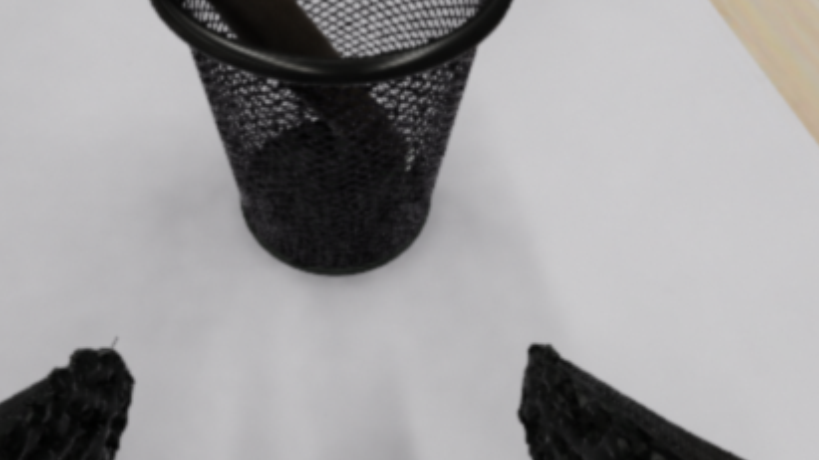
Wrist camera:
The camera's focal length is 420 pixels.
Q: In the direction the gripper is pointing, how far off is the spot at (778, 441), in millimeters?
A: 15
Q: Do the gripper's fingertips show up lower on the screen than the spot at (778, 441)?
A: no
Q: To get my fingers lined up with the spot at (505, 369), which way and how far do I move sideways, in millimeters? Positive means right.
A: +65
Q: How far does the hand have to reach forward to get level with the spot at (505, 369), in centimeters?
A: 3.9
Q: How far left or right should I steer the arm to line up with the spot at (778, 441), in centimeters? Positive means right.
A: +15.7
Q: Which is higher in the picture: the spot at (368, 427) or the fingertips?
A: the fingertips
